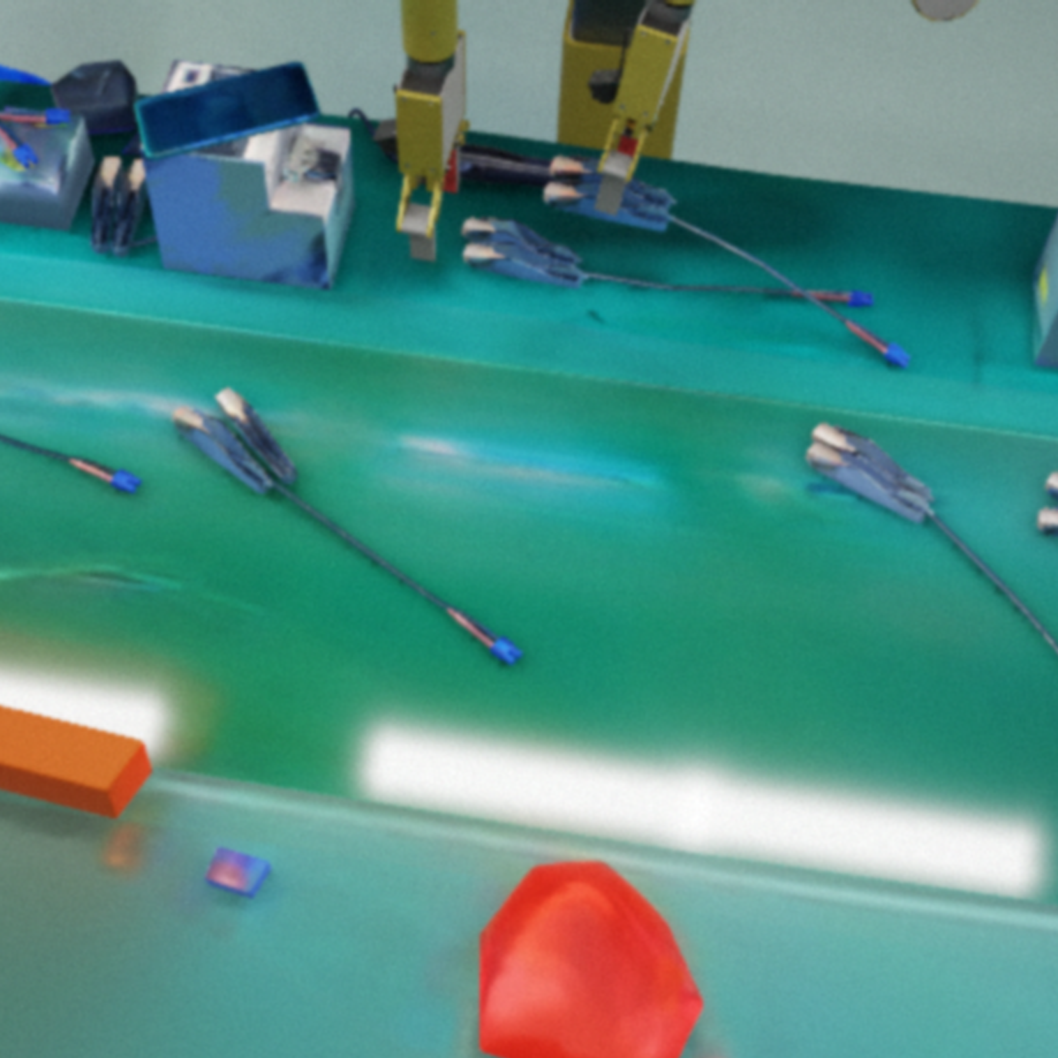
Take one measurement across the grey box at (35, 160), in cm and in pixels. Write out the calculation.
Actual span ≈ 10.8 cm
Edge pixels: (35, 122), (35, 225)
Span in the image = 225 − 122 = 103 px
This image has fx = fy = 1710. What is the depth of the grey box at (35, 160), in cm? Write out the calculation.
Depth = focal length × actual span ÷ span in the image = 1710 × 10.8 ÷ 103 = 179.3 cm
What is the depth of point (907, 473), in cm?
164.6
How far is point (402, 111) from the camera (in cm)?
147.4
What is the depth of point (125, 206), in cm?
184.4
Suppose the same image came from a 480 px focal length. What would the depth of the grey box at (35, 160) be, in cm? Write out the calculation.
Depth = focal length × actual span ÷ span in the image = 480 × 10.8 ÷ 103 = 50.3 cm
